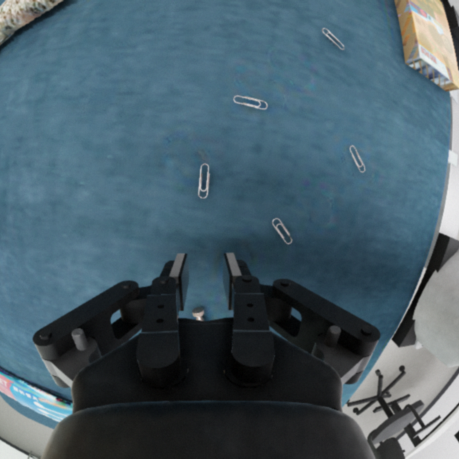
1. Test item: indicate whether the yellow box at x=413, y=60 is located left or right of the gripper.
Right.
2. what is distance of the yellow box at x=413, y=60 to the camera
Around 0.14 meters.
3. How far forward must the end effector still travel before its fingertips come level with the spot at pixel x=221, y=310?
Around 0.05 meters.
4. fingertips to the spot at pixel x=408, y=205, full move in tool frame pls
Right 0.22 meters, up 0.04 meters, forward 0.05 meters.
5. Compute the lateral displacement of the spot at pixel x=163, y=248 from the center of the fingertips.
Left 0.04 meters.
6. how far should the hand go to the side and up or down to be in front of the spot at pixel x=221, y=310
Right 0.02 meters, down 0.07 meters.
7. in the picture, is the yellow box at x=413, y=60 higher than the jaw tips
Yes.
